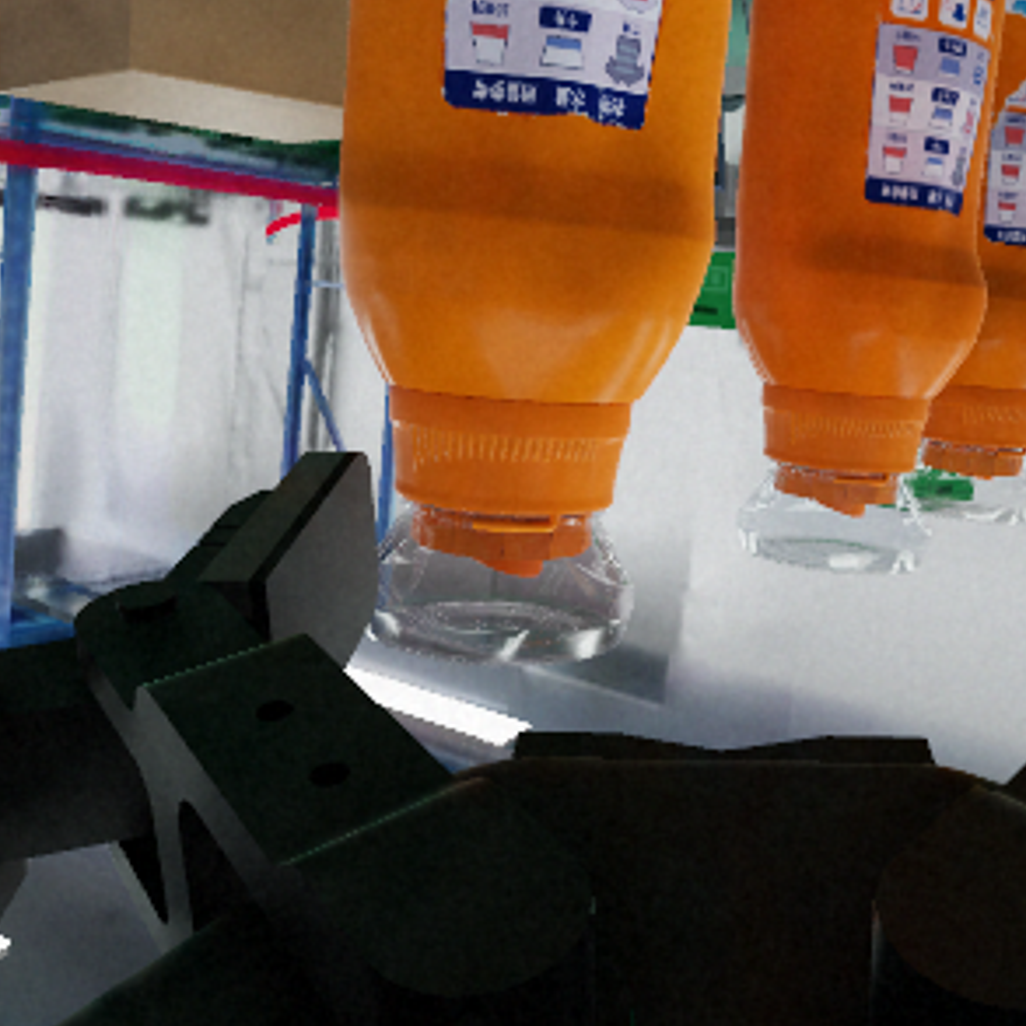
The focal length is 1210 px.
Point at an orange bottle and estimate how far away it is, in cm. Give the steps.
Location: (509, 218)
Edges: (347, 84), (720, 104)
Size in pixels = √((720 − 347)² + (104 − 84)²) = 374 px
Physical size ≈ 8.1 cm
Depth = focal length × physical size ÷ size in pixels = 1210 × 8.1 ÷ 374 = 26.2 cm
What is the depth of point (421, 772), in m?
0.076
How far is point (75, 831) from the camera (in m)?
0.104
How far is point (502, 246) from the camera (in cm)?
24.2
